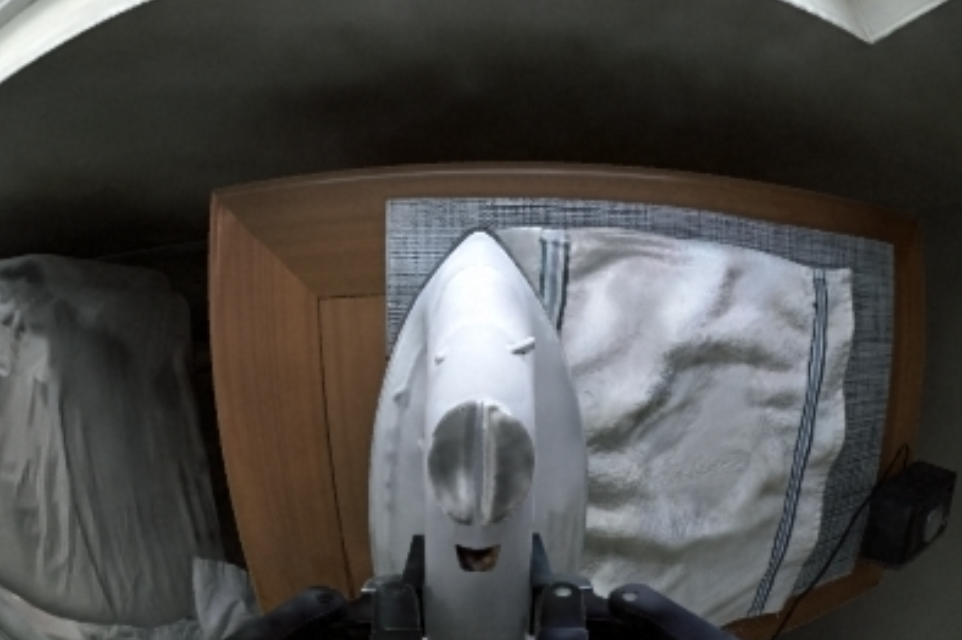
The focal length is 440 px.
From the wrist camera's point of view, how high or low is the black alarm clock located at (911,499) relative to the gripper's aim? No need to be exact. Tell me briefly.
Looks like 6 centimetres down.
What's the lateral misalignment of the black alarm clock located at (911,499) relative to the jaws? No need to be exact. Tell me briefly.
Estimate: 39 centimetres to the right.
depth from camera for the black alarm clock located at (911,499)
No need to be exact. Answer in a sentence.
I'd say 23 centimetres.
